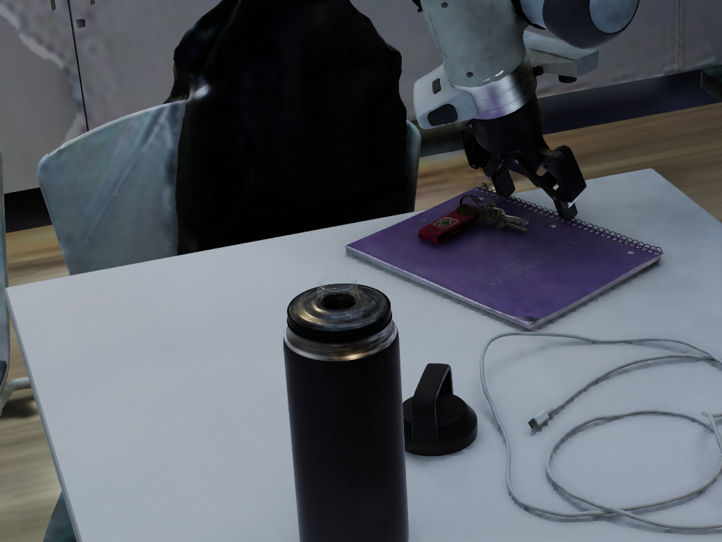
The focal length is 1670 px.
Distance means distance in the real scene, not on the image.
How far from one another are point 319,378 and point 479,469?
0.880 ft

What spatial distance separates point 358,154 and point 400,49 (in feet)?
5.743

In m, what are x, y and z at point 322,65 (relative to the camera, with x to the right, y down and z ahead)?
(-0.045, -0.241, 1.961)

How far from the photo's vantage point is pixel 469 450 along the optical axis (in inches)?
56.53

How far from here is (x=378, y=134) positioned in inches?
78.45

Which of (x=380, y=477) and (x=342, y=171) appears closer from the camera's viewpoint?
(x=380, y=477)

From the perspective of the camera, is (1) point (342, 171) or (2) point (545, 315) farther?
(1) point (342, 171)

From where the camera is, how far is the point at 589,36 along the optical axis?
1634 millimetres

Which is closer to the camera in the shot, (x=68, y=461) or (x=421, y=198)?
(x=68, y=461)

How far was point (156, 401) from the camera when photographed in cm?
153.8

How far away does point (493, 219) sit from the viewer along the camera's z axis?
180.3 cm

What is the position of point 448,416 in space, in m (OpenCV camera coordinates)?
(0.076, 0.125, 1.439)

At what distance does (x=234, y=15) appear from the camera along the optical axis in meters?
2.014

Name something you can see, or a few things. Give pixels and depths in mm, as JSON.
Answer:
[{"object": "purple book", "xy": [560, 276], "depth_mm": 1699}, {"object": "white cable", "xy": [608, 510], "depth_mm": 1331}, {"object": "small red key fob", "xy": [499, 219], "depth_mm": 1804}, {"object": "dark bottle", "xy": [331, 441], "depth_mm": 1214}]

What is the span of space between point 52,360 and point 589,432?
528mm

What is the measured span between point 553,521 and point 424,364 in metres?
0.279

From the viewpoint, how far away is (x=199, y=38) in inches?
80.29

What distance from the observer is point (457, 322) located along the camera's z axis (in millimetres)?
1643
